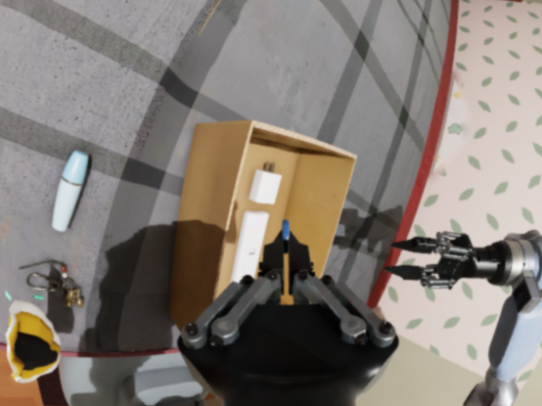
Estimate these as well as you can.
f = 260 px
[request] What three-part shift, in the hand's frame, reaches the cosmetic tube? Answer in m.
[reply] 0.22 m left, 0.03 m up, 0.02 m forward
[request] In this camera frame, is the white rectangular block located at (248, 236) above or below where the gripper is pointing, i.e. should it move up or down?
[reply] down
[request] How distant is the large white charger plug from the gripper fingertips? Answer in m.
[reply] 0.19 m
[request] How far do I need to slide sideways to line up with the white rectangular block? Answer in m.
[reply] 0.06 m left
